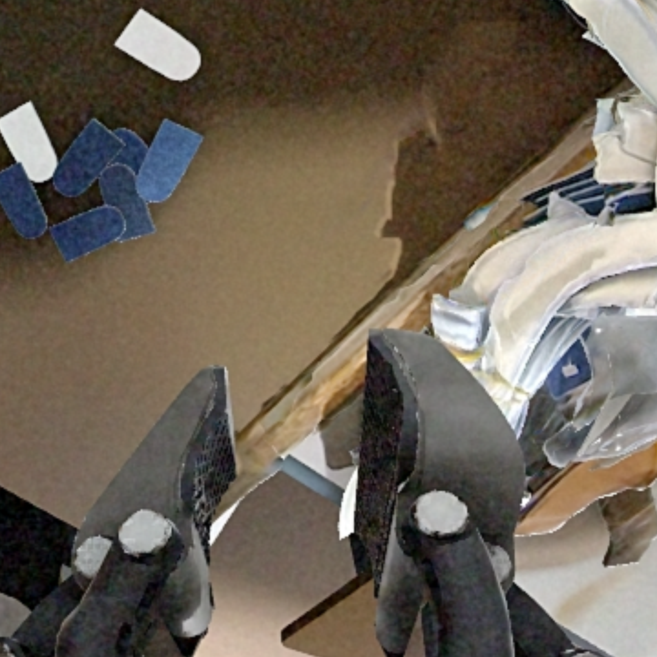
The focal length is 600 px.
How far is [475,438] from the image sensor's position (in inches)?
3.35

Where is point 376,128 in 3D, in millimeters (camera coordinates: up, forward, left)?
(92, 266, -22)

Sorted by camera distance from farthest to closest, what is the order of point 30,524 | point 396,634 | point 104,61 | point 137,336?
point 30,524
point 137,336
point 104,61
point 396,634

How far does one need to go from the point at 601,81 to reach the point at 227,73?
0.586 feet

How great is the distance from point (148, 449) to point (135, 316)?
0.203m

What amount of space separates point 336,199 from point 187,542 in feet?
0.710

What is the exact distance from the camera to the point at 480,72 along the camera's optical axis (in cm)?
25.8

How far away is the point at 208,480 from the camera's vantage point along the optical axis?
0.364ft

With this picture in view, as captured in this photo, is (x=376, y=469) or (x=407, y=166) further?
(x=407, y=166)

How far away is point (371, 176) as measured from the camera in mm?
276

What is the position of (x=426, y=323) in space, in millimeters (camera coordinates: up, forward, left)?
(3, 306, -50)

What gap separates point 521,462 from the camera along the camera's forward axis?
3.33 inches

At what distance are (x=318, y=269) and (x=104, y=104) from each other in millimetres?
128

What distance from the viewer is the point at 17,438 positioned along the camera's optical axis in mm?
315

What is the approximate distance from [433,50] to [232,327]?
16.6 centimetres

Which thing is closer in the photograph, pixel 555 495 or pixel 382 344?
pixel 382 344

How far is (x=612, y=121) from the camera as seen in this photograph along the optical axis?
254 millimetres

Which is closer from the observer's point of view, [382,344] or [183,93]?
[382,344]

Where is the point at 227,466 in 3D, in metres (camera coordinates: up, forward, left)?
(-0.028, 0.118, 0.021)

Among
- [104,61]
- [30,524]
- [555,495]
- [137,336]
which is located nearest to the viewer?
[104,61]

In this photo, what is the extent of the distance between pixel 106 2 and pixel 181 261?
0.128m

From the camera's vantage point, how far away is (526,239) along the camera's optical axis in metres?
0.246

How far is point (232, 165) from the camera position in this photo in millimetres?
266
